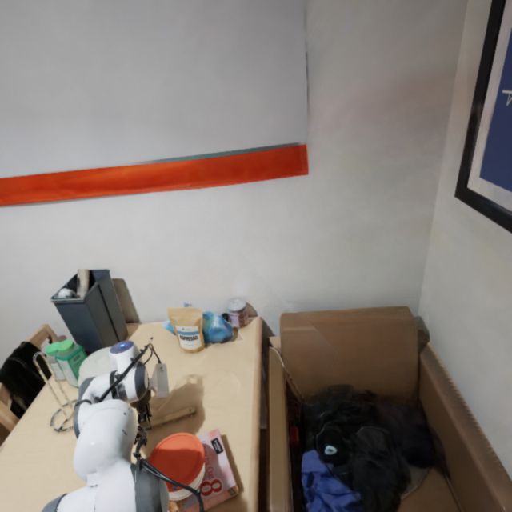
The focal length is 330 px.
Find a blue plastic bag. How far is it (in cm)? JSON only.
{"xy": [214, 328], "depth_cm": 145.0}
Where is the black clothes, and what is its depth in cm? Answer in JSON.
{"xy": [393, 438], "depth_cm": 132.7}
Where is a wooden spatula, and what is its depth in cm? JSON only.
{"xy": [159, 421], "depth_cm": 117.8}
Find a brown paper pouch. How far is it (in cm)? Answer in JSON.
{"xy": [189, 339], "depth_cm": 143.0}
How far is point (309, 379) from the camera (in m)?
1.468
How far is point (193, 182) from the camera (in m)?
1.337
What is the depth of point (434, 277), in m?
1.409
